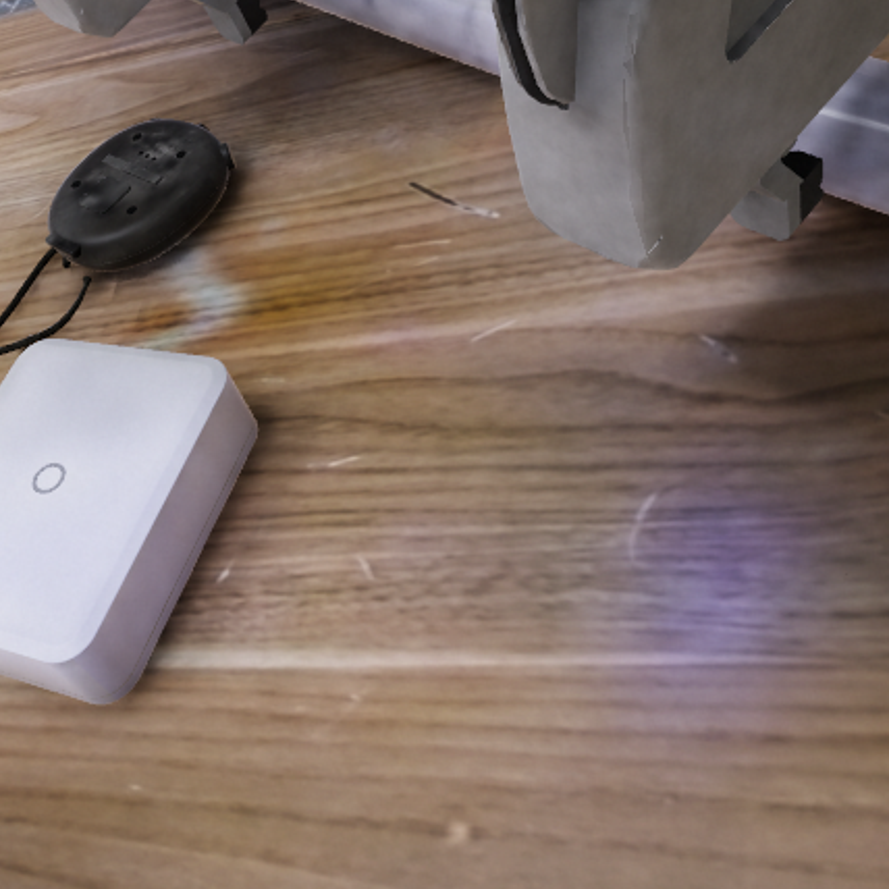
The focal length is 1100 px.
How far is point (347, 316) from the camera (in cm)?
34.6
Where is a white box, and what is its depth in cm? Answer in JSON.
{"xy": [59, 543], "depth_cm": 29.1}
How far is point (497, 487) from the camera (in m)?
0.29
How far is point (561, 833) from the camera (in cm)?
23.5
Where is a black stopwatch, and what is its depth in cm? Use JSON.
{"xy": [163, 171], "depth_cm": 39.1}
